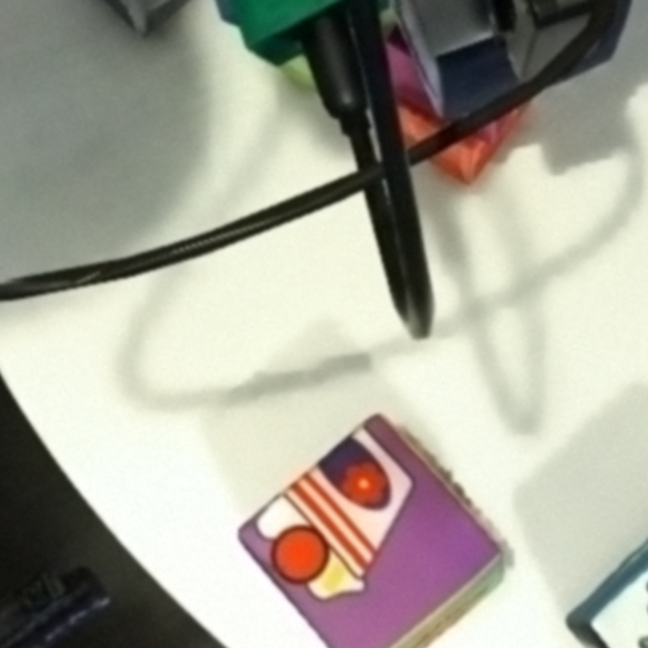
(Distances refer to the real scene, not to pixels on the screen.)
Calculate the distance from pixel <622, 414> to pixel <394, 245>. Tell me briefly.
Best guess: 34.9cm.
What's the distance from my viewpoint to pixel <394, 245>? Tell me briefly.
About 38.0cm.
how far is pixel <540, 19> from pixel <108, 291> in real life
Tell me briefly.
About 32.0cm apart.
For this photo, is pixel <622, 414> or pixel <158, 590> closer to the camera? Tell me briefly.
Pixel <622, 414>, by the look of it.
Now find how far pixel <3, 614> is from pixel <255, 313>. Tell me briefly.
~18.1cm
